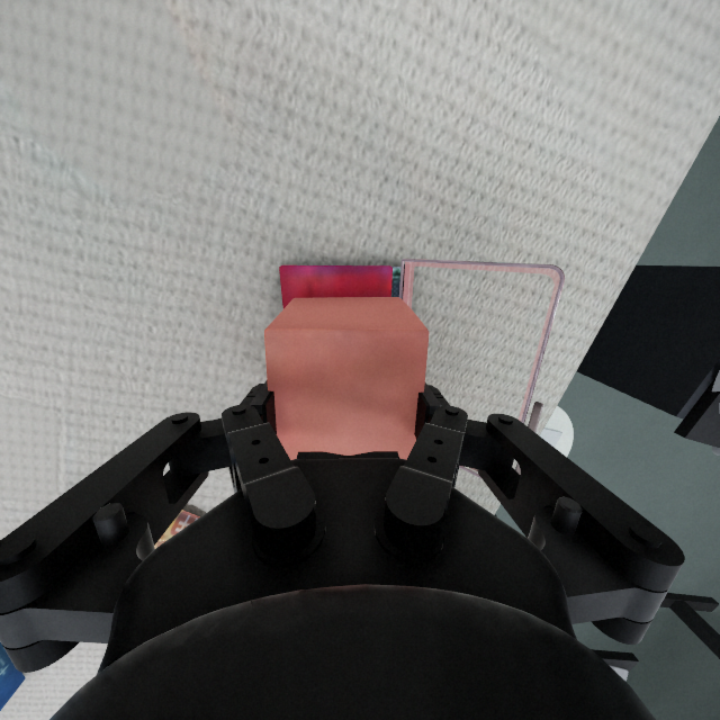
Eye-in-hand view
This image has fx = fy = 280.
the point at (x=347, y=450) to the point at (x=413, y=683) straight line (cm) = 12
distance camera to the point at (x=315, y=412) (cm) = 13
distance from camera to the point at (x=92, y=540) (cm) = 6
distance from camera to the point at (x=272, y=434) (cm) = 8
